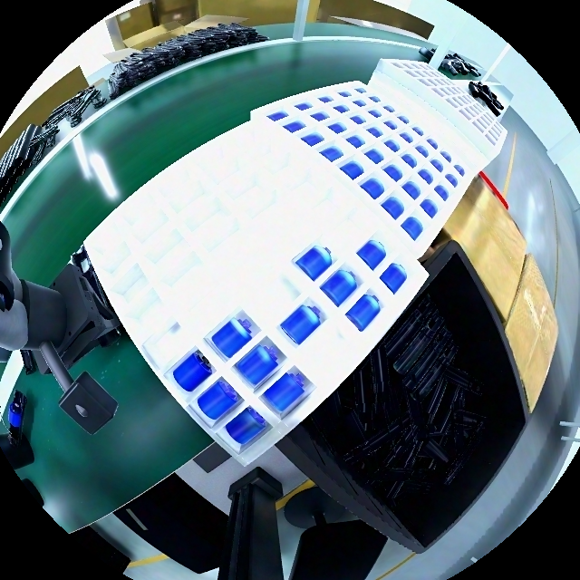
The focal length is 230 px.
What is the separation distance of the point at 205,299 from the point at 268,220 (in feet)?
0.414

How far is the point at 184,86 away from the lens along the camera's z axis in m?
0.361

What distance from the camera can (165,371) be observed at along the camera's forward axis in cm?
19.9

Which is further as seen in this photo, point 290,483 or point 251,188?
point 290,483

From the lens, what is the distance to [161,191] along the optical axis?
261 mm

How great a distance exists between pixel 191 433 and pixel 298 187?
1.156ft

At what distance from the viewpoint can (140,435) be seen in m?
0.206

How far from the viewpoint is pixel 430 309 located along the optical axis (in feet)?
1.375

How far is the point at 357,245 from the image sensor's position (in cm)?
25.2

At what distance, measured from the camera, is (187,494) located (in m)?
0.649

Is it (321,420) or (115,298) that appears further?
(321,420)

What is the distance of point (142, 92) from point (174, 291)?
0.602 metres

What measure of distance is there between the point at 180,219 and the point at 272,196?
0.116 metres

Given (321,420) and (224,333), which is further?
(321,420)

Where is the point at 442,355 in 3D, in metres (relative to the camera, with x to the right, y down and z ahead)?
(0.326, 0.140, 0.395)

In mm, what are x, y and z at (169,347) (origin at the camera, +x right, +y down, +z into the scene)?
(-141, 67, 234)

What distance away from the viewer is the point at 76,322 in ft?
0.429

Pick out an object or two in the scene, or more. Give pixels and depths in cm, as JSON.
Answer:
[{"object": "black strip", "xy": [381, 440], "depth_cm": 35.4}, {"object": "blue cylinder", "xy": [215, 405], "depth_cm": 19.8}]
